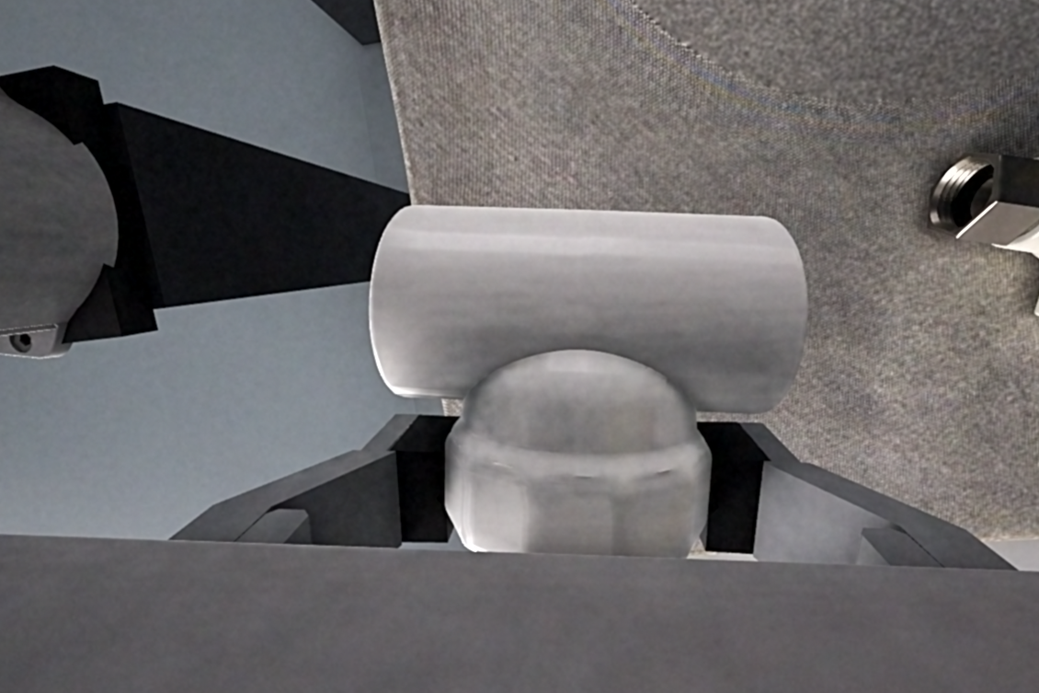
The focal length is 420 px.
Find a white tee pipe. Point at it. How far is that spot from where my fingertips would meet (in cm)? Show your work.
Where the fingertips would meet: pixel (576, 449), depth ≈ 9.0 cm
White tee pipe: pixel (575, 355), depth ≈ 6.0 cm
Ahead = object depth - fingertip depth = 6.0 - 9.0 = -3.0 cm
Right of the fingertips ≈ -0.1 cm
Down from the fingertips ≈ -2.3 cm
Straight-line distance = √(ahead² + right² + down²) = √((-3.0)² + (-0.1)² + (-2.3)²) = 3.8 cm
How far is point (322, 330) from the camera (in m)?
0.987
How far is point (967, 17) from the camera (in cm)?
12.6
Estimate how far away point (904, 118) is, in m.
0.131
